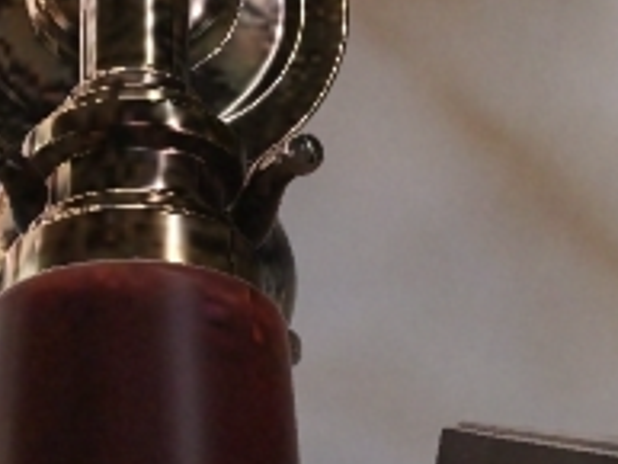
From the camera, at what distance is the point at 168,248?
0.494ft

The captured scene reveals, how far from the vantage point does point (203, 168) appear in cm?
16.3

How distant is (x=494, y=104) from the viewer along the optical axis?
46.8 centimetres

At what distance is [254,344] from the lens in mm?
149

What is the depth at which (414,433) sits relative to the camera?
420 mm

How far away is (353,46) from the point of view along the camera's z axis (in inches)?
18.61

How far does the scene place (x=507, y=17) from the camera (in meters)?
0.48

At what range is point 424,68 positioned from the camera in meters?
0.47

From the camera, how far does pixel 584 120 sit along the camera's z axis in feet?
1.54
